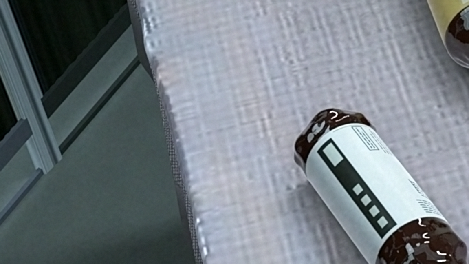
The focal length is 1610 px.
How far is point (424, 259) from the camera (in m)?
1.000
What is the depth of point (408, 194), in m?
1.039
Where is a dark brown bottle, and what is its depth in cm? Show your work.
Position in the image: (384, 218)
Edges: (348, 234), (415, 182)
Size in the image = sqrt((415 - 348)^2 + (234 - 182)^2) = 85 px
Real size ≈ 5.6 cm
Distance from the camera = focal length * real size / size in the image = 1610 * 5.6 / 85 = 106.1 cm
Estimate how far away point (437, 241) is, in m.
1.006
